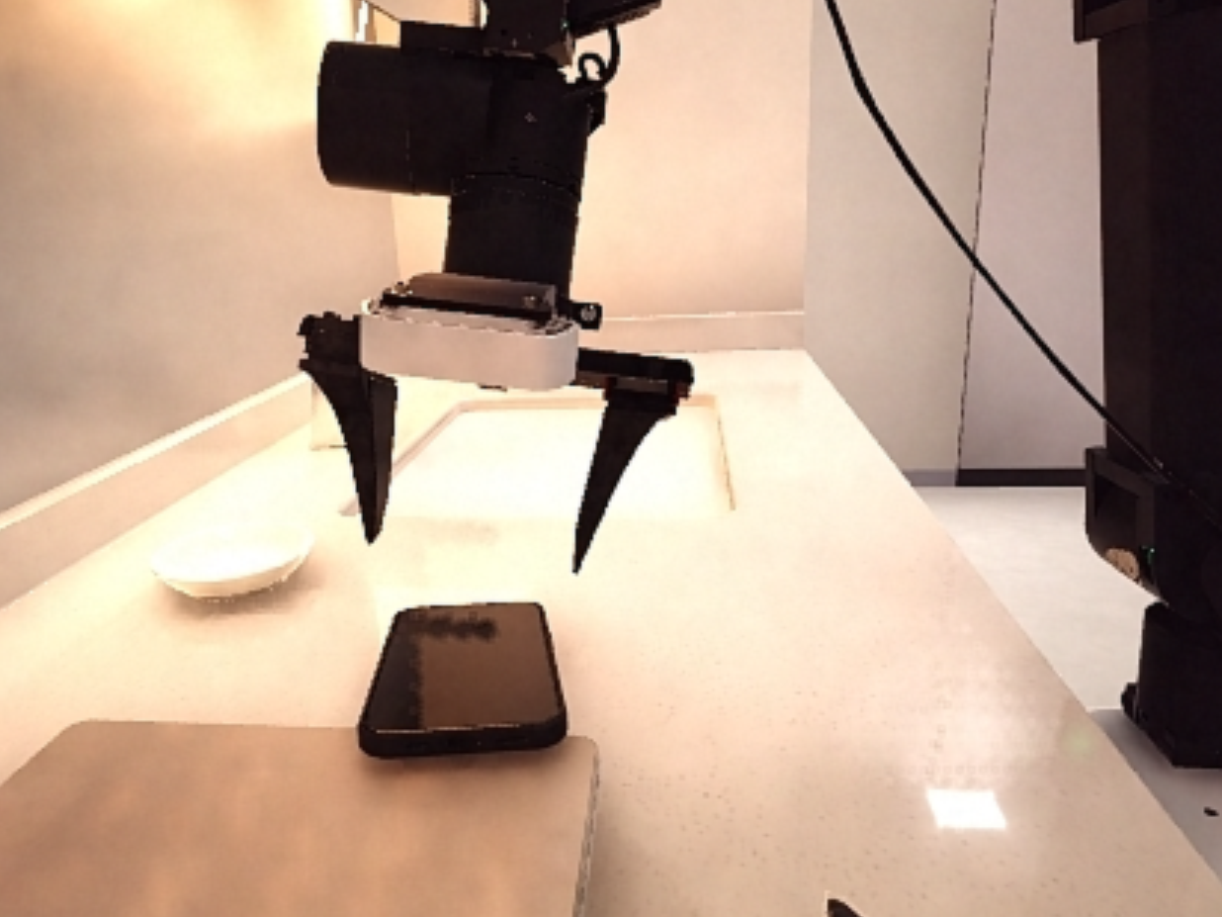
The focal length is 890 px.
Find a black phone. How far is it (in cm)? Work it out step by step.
Position in the image: (446, 704)
Endpoints: (371, 684), (557, 673)
Apparent size = √((557 - 371)² + (684 - 673)²) = 186 px
Real size ≈ 8.0 cm
Distance = focal length × real size / apparent size = 890 × 8.0 / 186 = 38.3 cm
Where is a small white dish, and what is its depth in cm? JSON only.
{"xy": [223, 547], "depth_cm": 60.5}
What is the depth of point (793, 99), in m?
1.219
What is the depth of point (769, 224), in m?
1.270
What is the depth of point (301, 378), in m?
0.995
